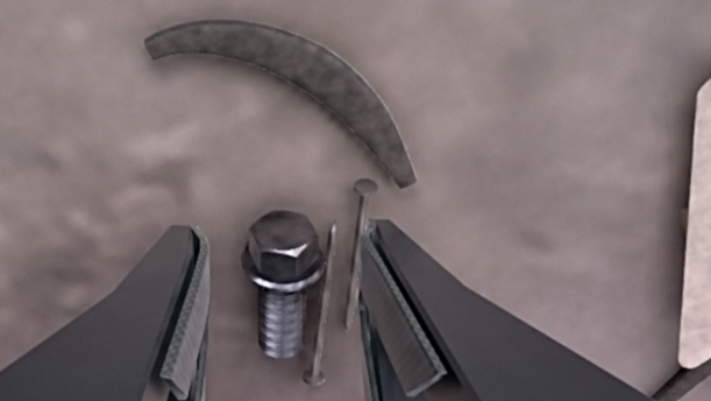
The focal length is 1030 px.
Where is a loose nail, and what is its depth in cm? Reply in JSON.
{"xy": [360, 184], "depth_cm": 17.2}
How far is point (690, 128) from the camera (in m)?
0.17
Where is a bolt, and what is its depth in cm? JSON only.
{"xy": [291, 250], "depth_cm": 16.6}
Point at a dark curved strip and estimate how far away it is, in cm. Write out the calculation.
Pixel: (324, 75)
Edges: (182, 23), (401, 137)
Size in the image = √((401 - 182)² + (137 - 23)²) = 247 px
Actual size ≈ 4.0 cm
Distance = focal length × actual size / size in the image = 1030 × 4.0 / 247 = 16.7 cm
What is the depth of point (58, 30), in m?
0.16
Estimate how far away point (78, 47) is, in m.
0.16
